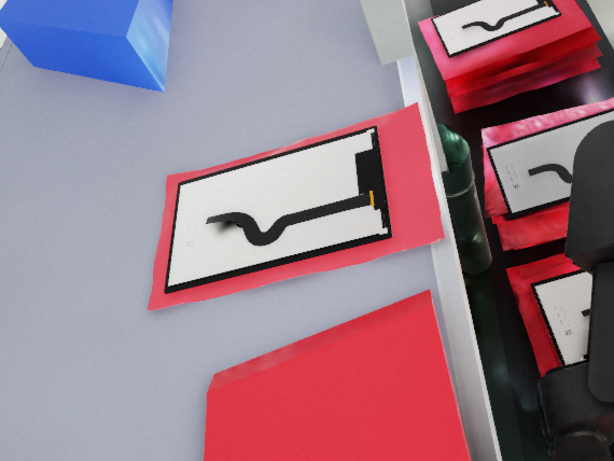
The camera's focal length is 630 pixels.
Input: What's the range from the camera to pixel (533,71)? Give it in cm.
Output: 121.5 cm
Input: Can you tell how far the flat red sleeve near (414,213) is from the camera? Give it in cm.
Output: 56.5 cm
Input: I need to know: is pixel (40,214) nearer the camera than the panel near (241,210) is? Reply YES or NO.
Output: NO
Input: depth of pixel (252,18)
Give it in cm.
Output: 86.7 cm
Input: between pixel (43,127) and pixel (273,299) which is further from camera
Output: Pixel (43,127)
